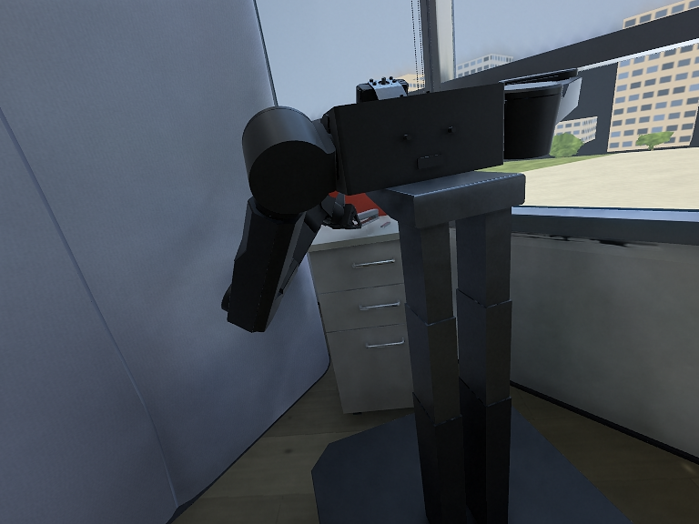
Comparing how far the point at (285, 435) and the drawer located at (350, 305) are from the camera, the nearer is the drawer located at (350, 305).
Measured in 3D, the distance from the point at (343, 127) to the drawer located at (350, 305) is 722 millimetres.
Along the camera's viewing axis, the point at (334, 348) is 1121 millimetres out.
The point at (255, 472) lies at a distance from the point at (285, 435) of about 166 millimetres.
